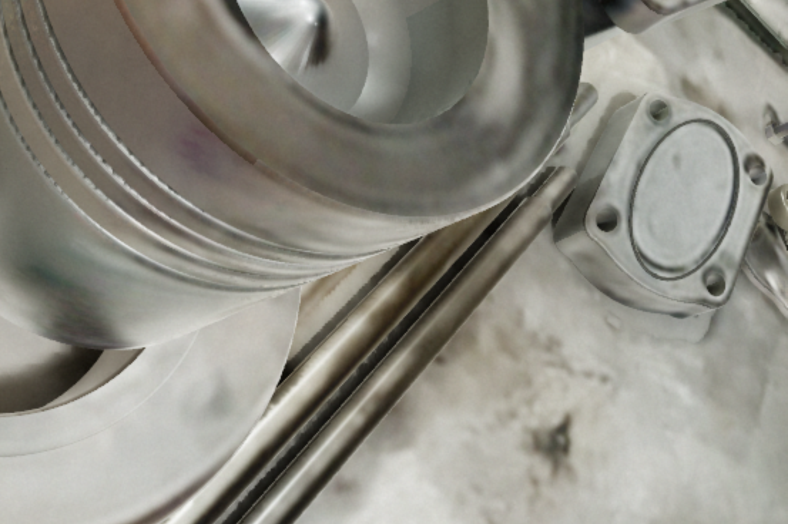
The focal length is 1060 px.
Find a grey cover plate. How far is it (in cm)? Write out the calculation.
Location: (693, 198)
Edges: (585, 166), (747, 247)
Size in the image = sqrt((747 - 585)**2 + (247 - 166)**2) = 181 px
True size ~ 7.3 cm
Depth = focal length * true size / size in the image = 1060 * 7.3 / 181 = 42.8 cm
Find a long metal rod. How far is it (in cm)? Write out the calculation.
Location: (389, 380)
Edges: (357, 388), (387, 415)
Size in the image = sqrt((387 - 357)**2 + (415 - 388)**2) = 40 px
True size ~ 1.2 cm
Depth = focal length * true size / size in the image = 1060 * 1.2 / 40 = 31.8 cm
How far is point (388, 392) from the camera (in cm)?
32.0
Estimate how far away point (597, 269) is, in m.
0.383
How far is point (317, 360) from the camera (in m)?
0.312
